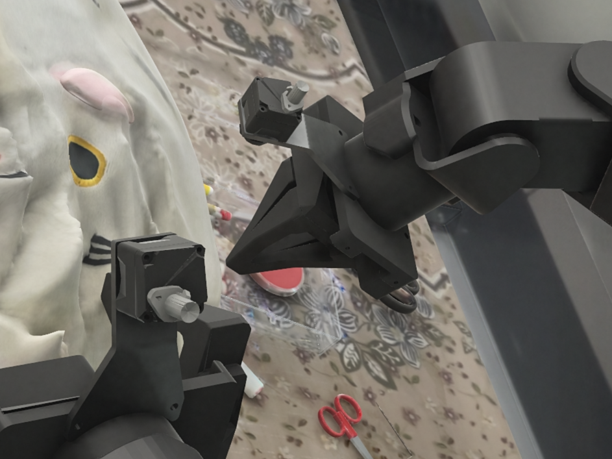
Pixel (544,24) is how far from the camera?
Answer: 100.9 inches.
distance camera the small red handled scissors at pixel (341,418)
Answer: 42.5 inches.
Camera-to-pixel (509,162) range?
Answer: 38.2 inches.
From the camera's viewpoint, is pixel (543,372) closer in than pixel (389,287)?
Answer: No.
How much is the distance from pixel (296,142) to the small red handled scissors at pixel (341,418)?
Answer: 7.4 inches.
